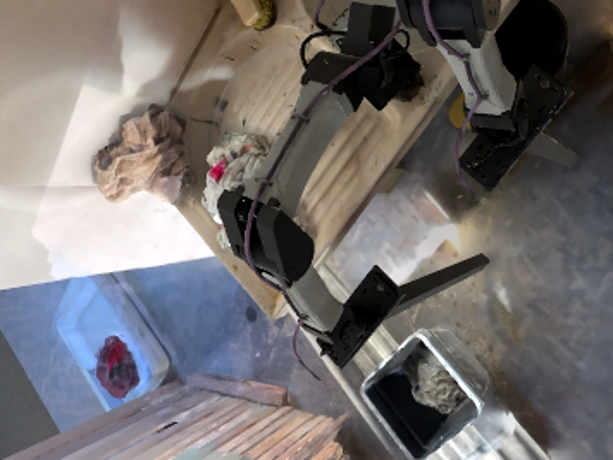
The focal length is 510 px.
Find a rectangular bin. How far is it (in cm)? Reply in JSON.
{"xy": [408, 428], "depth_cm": 171.8}
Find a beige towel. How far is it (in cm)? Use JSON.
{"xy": [121, 166], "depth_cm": 113.2}
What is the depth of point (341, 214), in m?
1.028
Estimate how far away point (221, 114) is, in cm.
126.5
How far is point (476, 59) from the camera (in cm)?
58.7
